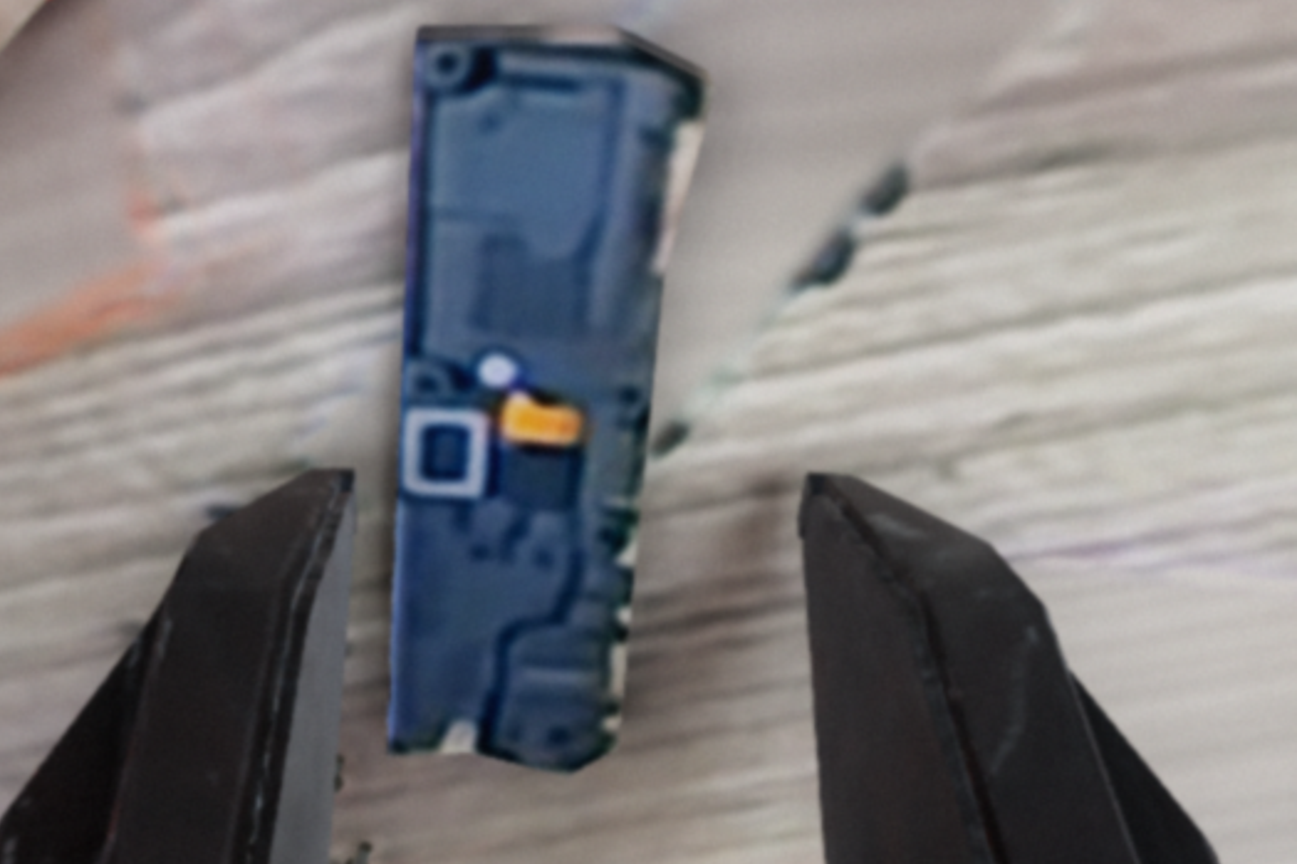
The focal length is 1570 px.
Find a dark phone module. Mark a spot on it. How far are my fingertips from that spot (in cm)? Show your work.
Where the fingertips would meet: pixel (579, 495), depth ≈ 12.3 cm
Dark phone module: pixel (575, 139), depth ≈ 11.1 cm
Forward = object depth - fingertip depth = 11.1 - 12.3 = -1.2 cm
Right of the fingertips ≈ -0.1 cm
Down from the fingertips ≈ -2.5 cm
Total distance = √(forward² + right² + down²) = √((-1.2)² + (-0.1)² + (-2.5)²) = 2.8 cm
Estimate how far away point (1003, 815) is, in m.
0.079
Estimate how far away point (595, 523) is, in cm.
12.9
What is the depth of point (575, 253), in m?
0.116
